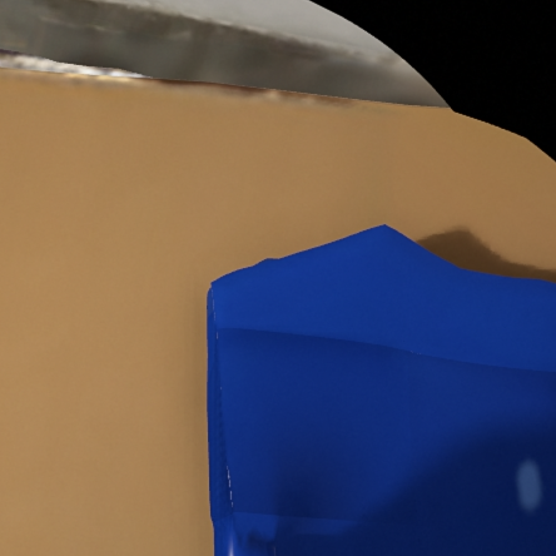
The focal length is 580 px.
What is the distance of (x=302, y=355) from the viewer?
138mm

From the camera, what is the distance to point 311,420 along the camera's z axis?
131 mm

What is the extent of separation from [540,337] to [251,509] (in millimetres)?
92

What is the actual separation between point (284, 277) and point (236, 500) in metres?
0.05

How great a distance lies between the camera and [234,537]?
0.11 m

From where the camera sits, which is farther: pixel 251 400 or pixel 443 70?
pixel 251 400

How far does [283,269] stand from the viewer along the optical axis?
0.457 ft

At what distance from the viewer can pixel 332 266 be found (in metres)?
0.14

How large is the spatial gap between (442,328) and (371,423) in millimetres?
32

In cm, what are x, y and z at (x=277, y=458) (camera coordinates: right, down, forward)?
(0.0, 3.8, 12.1)

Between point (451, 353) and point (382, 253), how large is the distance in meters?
0.03

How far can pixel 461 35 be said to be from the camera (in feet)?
0.06

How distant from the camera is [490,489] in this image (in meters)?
0.14

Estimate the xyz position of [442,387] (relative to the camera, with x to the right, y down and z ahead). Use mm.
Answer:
(40, 27, 146)

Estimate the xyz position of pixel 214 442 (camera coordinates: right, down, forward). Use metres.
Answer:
(-0.016, 0.043, 0.147)

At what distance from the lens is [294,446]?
0.411 ft

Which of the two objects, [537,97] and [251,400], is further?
[251,400]

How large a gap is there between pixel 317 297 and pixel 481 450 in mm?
55

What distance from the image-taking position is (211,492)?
153 millimetres

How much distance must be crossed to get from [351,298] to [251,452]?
0.04 m
